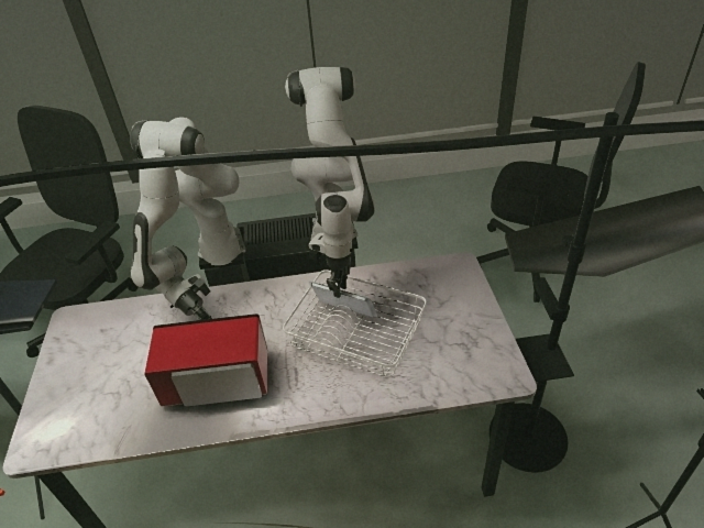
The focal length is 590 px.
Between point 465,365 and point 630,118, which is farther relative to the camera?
point 630,118

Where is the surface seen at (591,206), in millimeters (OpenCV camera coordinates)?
(663, -160, 1625)

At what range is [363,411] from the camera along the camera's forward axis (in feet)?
5.735

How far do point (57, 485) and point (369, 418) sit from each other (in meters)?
0.998

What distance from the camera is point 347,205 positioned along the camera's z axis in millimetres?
1704

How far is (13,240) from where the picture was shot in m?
2.818

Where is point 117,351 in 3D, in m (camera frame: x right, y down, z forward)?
(-0.793, 0.295, 1.982)

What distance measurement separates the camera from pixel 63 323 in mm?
2092

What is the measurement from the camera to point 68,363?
6.416 ft

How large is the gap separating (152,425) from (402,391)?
75.9 cm

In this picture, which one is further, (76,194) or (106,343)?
(76,194)

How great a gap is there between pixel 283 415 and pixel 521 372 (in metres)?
0.744

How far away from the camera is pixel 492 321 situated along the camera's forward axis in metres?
1.976

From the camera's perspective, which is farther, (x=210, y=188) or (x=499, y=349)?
(x=210, y=188)

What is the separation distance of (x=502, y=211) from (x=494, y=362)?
3.839 feet

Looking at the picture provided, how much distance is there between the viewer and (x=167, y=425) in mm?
1756

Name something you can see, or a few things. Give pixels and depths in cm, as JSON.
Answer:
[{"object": "red oven", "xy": [226, 361], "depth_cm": 168.0}]

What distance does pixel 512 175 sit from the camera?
119.56 inches
